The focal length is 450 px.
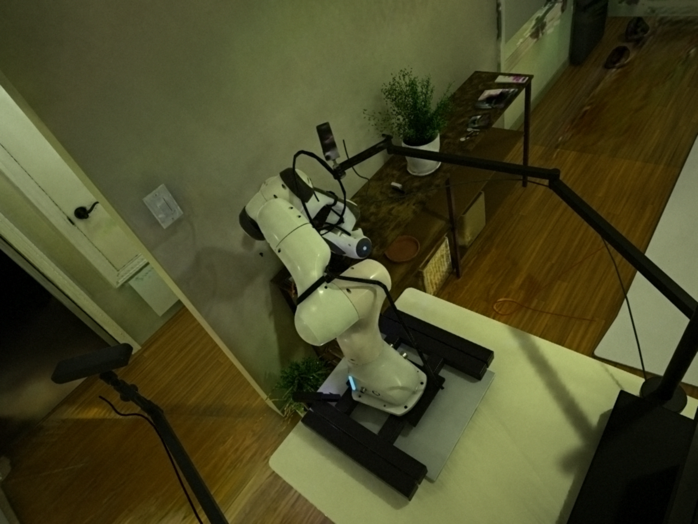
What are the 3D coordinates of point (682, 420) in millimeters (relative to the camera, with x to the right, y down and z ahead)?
(727, 344, 970)

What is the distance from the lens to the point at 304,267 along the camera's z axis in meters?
1.008

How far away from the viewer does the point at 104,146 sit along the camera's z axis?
47.62 inches

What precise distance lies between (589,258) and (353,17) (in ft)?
5.753

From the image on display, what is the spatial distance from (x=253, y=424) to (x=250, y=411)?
0.257ft

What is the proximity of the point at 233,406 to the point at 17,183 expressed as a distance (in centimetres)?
149.9

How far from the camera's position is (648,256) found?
2.348 metres

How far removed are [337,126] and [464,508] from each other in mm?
1466

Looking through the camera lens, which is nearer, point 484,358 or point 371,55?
point 484,358

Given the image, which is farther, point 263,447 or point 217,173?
point 263,447

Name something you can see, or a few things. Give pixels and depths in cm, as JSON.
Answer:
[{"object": "light switch", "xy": [158, 199], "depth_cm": 137.3}, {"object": "potted plant", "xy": [431, 142], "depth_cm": 196.1}]

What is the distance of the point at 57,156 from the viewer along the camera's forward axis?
2.172 meters

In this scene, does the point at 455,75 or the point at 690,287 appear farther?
the point at 455,75

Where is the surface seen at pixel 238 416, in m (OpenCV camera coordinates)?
(-0.578, 0.809, 2.329)

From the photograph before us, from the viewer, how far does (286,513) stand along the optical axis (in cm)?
194.2

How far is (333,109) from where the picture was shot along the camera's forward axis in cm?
184.0

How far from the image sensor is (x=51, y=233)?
2.264 meters

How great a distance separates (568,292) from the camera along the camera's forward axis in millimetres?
2333
